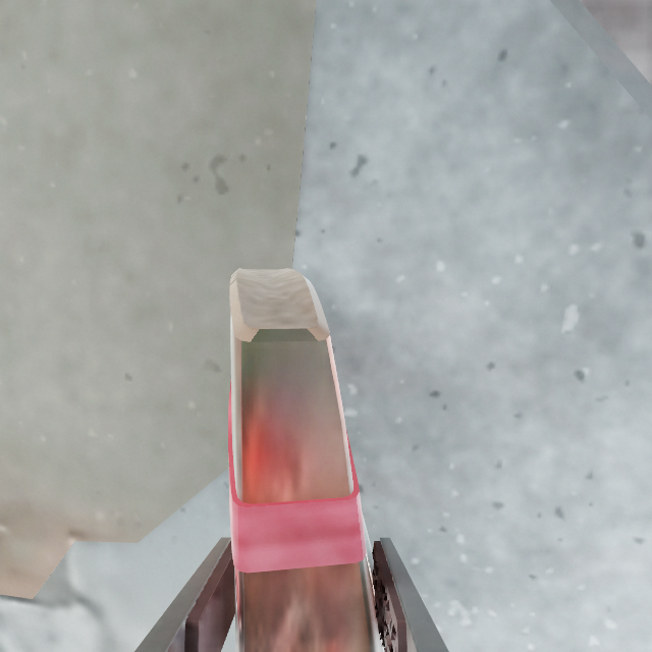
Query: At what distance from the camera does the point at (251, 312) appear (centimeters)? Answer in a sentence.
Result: Seen from the camera, the point at (251, 312) lies at a depth of 12 cm.
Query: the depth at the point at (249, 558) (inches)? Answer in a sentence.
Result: From where the picture was taken, the point at (249, 558) is about 5 in away.
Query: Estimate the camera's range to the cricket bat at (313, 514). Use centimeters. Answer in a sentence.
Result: The distance from the camera to the cricket bat at (313, 514) is 12 cm.
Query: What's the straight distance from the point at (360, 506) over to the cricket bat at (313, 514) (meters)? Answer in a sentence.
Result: Taking depth into account, the point at (360, 506) and the cricket bat at (313, 514) are 0.01 m apart.
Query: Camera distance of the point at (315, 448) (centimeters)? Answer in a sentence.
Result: The camera is separated from the point at (315, 448) by 11 cm.
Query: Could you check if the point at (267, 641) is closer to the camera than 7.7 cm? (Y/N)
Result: N
